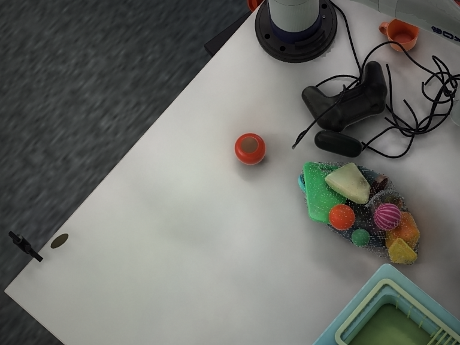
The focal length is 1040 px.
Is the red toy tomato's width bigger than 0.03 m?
Yes
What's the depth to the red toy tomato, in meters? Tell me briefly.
1.87 m from the camera.
